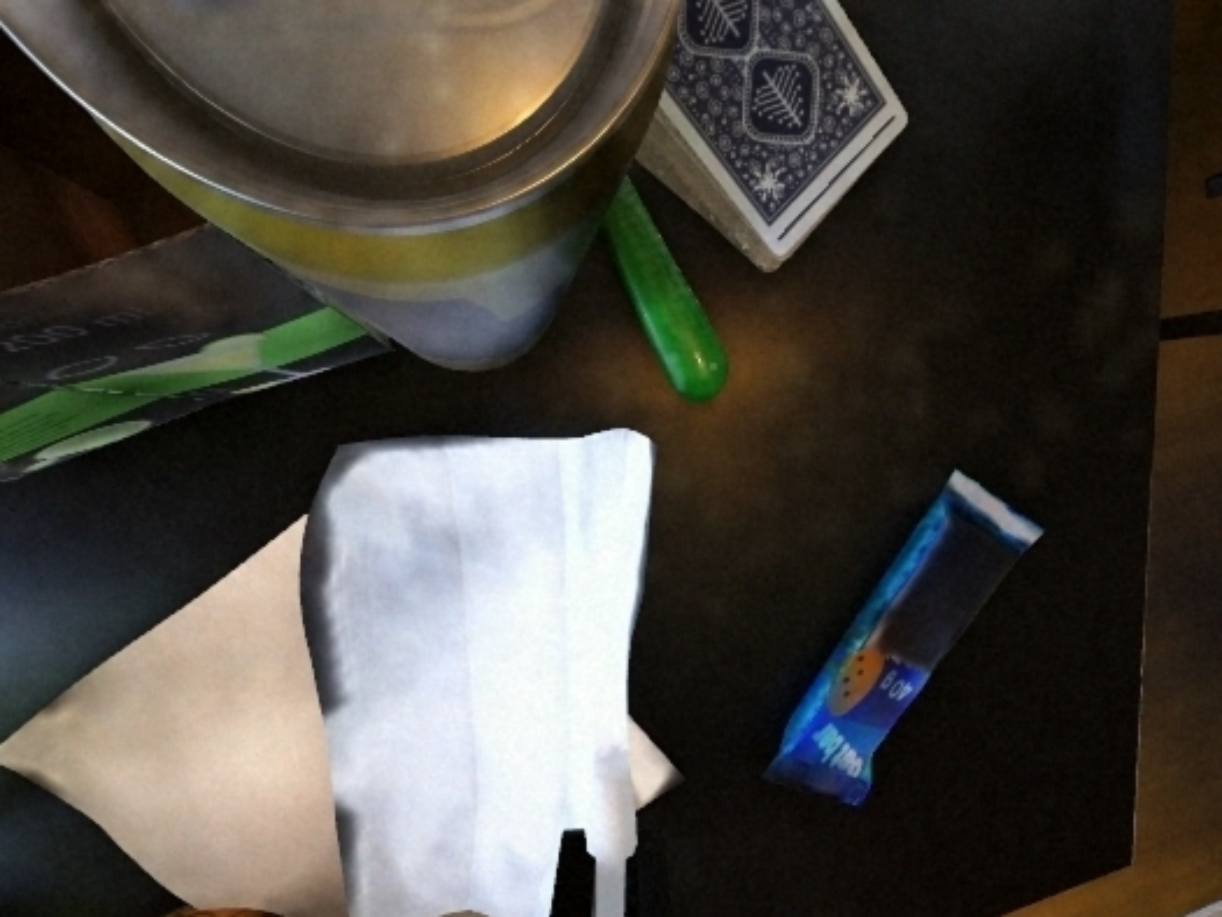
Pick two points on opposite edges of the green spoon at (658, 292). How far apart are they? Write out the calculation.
Actual span: about 2.0 cm
Opposite edges: (633, 305), (686, 279)
Apparent span = sqrt((686 - 633)^2 + (305 - 279)^2) = 59 px
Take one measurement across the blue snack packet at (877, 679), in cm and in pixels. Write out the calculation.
Actual span: about 14.2 cm
Opposite edges: (803, 790), (999, 500)
Apparent span = sqrt((999 - 803)^2 + (790 - 500)^2) = 350 px
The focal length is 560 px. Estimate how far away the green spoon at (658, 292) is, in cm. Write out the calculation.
Depth = focal length * actual span / apparent span = 560 * 2.0 / 59 = 19.0 cm
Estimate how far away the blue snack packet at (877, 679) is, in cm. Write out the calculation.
Depth = focal length * actual span / apparent span = 560 * 14.2 / 350 = 22.7 cm
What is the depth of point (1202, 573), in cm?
128.4
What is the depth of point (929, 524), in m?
0.220
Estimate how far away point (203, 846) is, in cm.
19.5
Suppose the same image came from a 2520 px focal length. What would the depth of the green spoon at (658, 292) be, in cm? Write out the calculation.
Depth = focal length * actual span / apparent span = 2520 * 2.0 / 59 = 85.4 cm
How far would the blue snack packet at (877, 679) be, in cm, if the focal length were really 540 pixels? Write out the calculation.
Depth = focal length * actual span / apparent span = 540 * 14.2 / 350 = 21.9 cm
